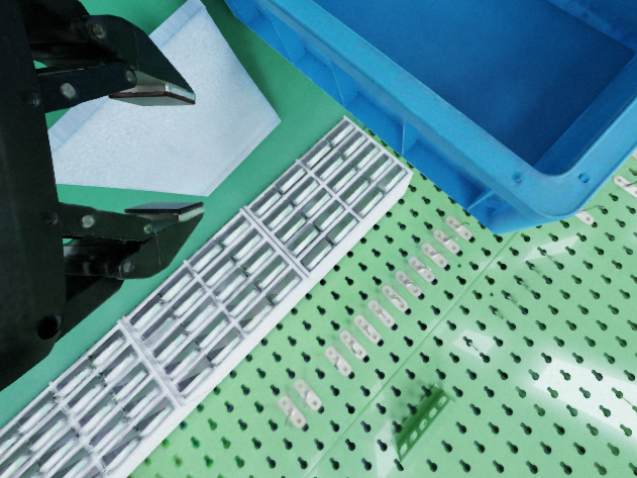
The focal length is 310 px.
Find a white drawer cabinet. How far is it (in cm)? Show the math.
Location: (212, 327)
Opposite edges: (179, 267), (253, 347)
Size in pixels = sqrt((253 - 179)**2 + (347 - 267)**2) = 109 px
Real size ~ 24.0 cm
Distance = focal length * real size / size in pixels = 310 * 24.0 / 109 = 68.3 cm
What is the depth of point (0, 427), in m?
0.604
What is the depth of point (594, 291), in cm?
76.6
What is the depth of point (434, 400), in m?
0.708
